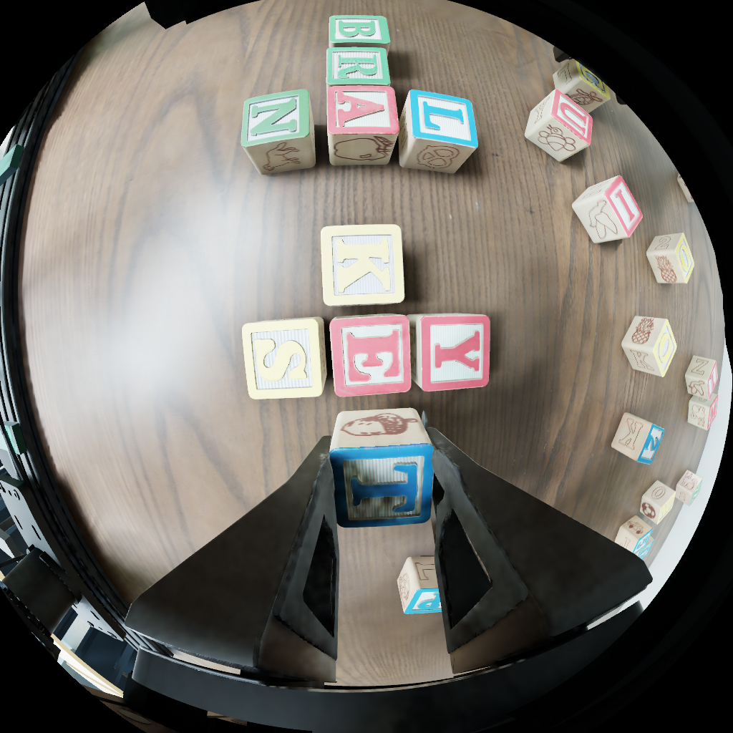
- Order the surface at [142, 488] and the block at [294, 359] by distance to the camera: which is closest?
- the block at [294, 359]
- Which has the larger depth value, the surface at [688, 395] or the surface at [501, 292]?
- the surface at [688, 395]
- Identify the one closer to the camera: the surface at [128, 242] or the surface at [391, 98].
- the surface at [391, 98]
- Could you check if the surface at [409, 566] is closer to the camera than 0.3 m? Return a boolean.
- true
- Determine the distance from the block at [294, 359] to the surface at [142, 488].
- about 0.154 m
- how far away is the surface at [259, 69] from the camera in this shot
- about 0.103 m
